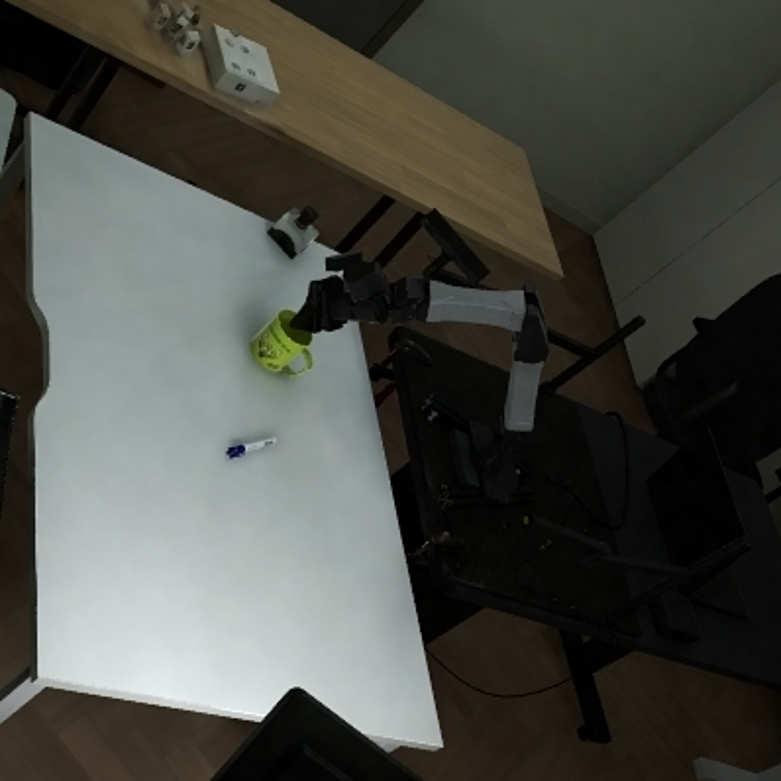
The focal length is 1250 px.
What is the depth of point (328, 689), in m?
2.122
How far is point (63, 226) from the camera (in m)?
2.305
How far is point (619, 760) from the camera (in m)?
3.780
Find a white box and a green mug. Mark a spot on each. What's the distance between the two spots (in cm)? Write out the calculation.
White box: at (232, 73), depth ≈ 296.6 cm
Green mug: at (287, 346), depth ≈ 242.0 cm
Gap across the image ≈ 71.9 cm
Depth gap = 296.6 - 242.0 = 54.6 cm
Total distance = sqrt(gap across the image^2 + depth gap^2) = sqrt(71.9^2 + 54.6^2) = 90.3 cm
